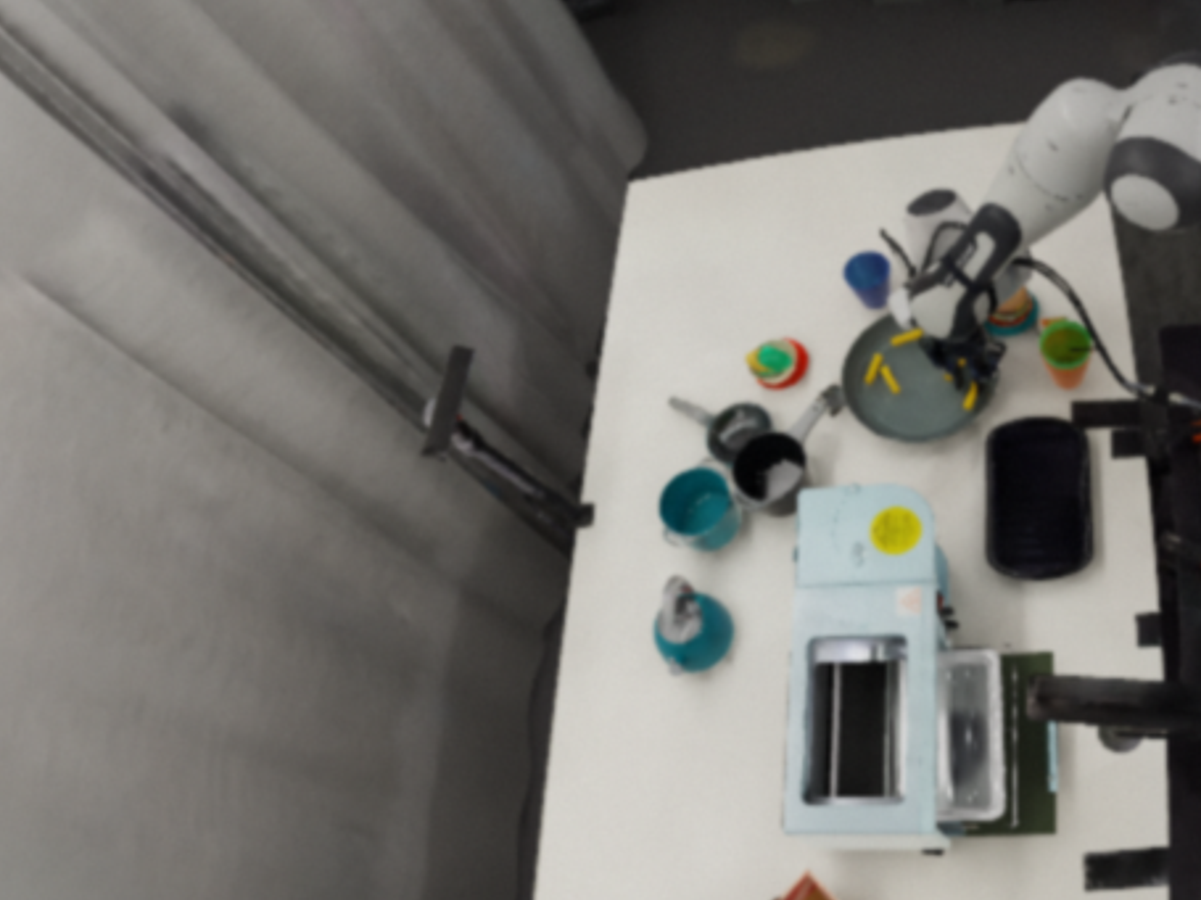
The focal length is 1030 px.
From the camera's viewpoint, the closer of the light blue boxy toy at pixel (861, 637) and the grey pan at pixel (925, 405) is the light blue boxy toy.
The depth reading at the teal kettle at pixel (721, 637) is 5 ft.
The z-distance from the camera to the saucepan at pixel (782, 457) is 5 ft.
